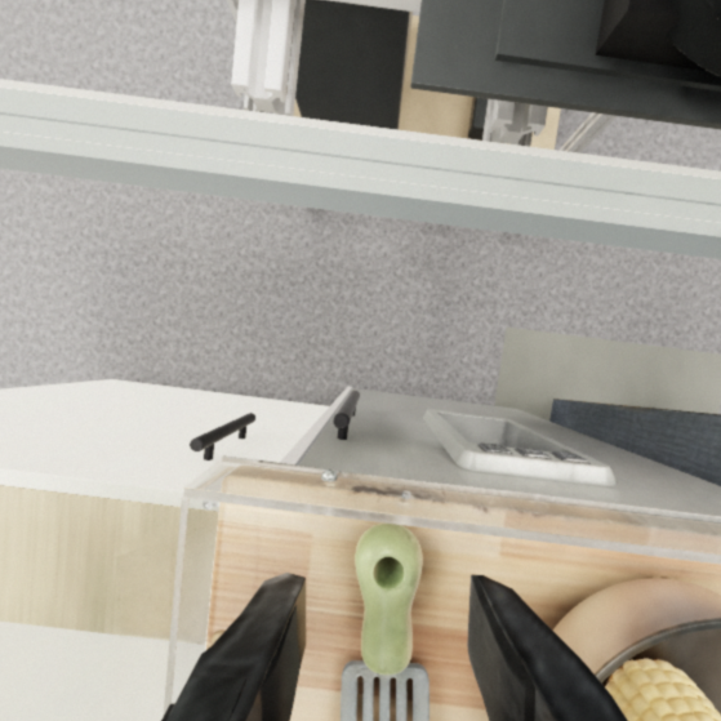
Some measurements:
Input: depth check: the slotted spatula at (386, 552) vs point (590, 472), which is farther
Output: Point (590, 472).
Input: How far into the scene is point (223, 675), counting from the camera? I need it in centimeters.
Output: 6.5 cm.
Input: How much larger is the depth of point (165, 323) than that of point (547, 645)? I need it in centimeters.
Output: 67.4 cm.
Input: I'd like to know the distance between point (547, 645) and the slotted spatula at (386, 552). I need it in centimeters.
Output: 4.9 cm.
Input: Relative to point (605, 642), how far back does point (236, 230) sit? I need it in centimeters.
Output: 63.6 cm.
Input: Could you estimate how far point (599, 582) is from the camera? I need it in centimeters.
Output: 12.0 cm.
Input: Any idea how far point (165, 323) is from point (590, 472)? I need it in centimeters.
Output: 77.4 cm.
